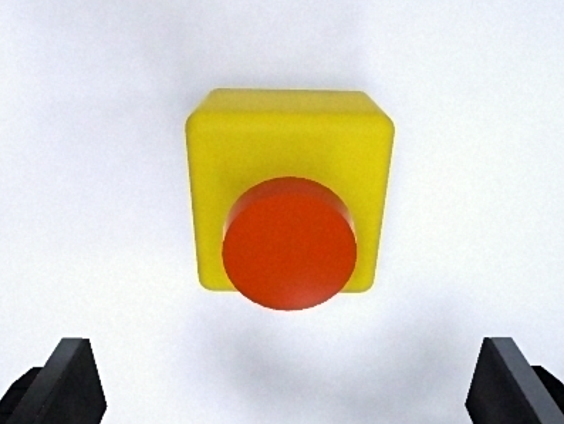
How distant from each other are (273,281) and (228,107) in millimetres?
61

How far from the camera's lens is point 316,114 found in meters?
0.145

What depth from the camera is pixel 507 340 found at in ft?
0.303

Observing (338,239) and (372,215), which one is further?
(372,215)

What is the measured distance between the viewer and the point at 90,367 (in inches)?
3.70

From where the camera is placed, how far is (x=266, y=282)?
0.131 metres

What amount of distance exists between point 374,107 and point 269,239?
0.210 feet

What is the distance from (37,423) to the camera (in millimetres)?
74

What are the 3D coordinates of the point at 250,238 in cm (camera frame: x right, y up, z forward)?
(-0.9, -0.8, 12.6)

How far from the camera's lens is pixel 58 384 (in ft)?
0.268

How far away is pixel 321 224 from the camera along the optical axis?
12.4 cm

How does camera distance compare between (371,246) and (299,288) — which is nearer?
(299,288)

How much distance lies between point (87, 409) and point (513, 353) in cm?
9.1

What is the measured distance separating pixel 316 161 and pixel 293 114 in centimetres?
1.7

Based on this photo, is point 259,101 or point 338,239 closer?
point 338,239

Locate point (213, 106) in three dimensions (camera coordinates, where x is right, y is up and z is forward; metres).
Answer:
(-0.023, 0.036, 0.152)

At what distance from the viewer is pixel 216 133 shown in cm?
14.3

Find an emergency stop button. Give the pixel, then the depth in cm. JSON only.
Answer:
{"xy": [317, 161], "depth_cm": 14.7}
